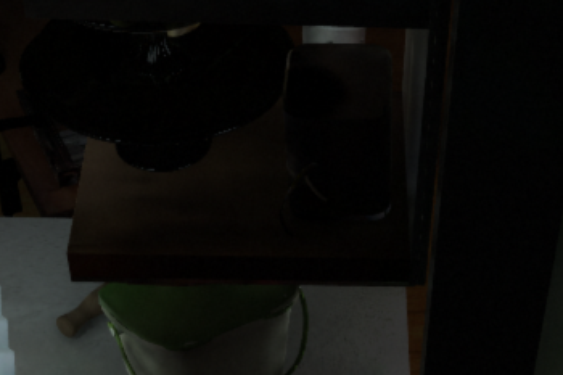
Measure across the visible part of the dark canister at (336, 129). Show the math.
Real size: about 20.1 cm
Endpoints: (336, 43), (336, 220)
Size in pixels = 220 - 43 = 177 px
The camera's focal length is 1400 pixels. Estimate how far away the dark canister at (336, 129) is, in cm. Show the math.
Depth = focal length * real size / size in pixels = 1400 * 20.1 / 177 = 159.0 cm
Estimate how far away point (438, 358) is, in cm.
150.7
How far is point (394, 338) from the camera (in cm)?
223.3
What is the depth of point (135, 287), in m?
1.971
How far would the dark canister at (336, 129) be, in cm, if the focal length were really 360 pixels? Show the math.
Depth = focal length * real size / size in pixels = 360 * 20.1 / 177 = 40.9 cm
